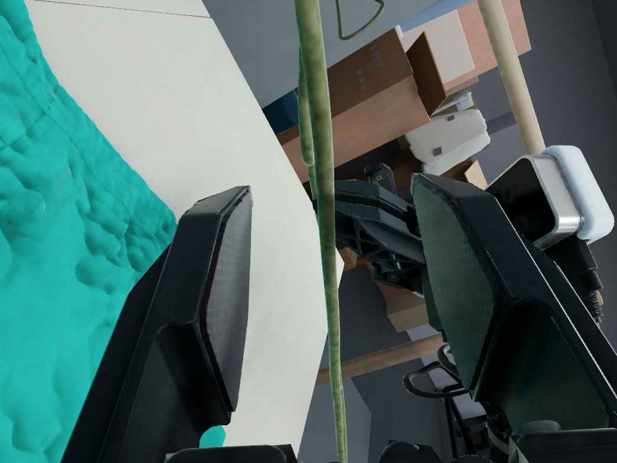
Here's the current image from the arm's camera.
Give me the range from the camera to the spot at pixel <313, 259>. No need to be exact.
Approximately 57 centimeters
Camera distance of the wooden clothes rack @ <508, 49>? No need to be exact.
Approximately 53 centimeters
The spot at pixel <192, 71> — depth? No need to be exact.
Approximately 46 centimeters
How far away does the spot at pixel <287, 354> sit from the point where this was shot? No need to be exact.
Approximately 41 centimeters
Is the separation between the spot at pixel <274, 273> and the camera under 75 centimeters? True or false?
True
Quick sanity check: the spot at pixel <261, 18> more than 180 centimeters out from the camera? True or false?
False
